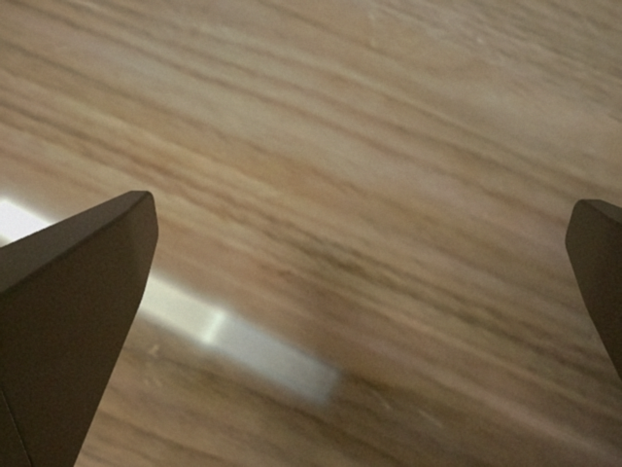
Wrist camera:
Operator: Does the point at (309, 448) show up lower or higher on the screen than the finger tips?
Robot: lower
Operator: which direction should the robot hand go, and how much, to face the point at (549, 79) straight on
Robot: 2.4 inches right / 0.3 inches up
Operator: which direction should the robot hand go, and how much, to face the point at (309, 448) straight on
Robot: 0.4 inches left / 3.1 inches down
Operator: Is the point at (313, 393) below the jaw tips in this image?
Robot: yes
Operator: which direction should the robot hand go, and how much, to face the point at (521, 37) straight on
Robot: 2.0 inches right / 0.8 inches up
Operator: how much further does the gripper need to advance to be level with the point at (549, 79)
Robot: 2.8 inches
